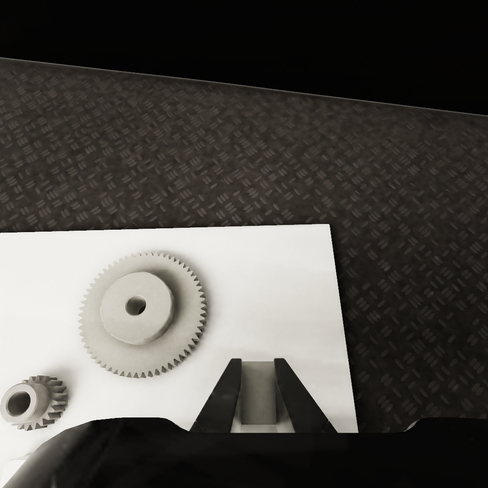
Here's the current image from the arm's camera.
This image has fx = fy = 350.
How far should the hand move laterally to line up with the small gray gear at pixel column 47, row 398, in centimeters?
About 9.1 cm to the left.
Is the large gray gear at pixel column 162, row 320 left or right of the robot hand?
Easy: left.
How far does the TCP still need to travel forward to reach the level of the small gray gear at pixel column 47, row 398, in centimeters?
I'd say 1.0 cm.
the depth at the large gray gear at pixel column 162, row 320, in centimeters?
Approximately 16.2 cm.
